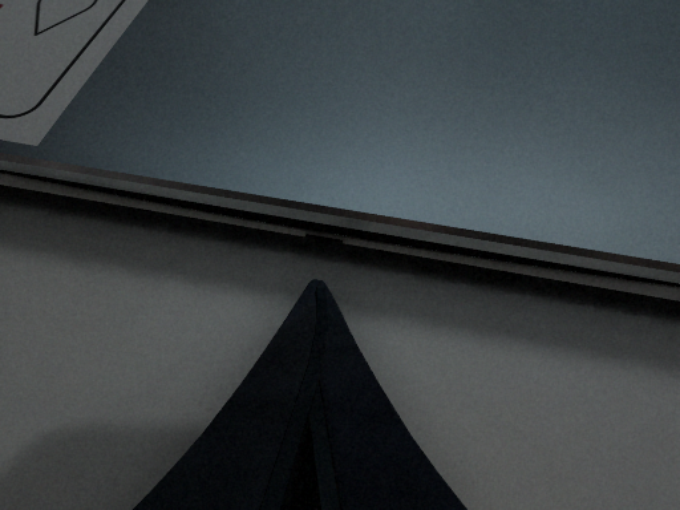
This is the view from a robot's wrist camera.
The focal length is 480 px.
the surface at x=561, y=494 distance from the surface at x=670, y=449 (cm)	2.5
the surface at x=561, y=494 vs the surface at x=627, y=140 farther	surface at x=627, y=140
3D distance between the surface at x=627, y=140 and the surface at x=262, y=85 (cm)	8.7
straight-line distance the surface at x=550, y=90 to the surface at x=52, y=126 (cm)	12.0
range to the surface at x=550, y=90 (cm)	12.0
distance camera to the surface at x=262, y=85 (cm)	12.1
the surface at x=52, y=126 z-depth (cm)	11.3
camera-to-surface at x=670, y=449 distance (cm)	9.6
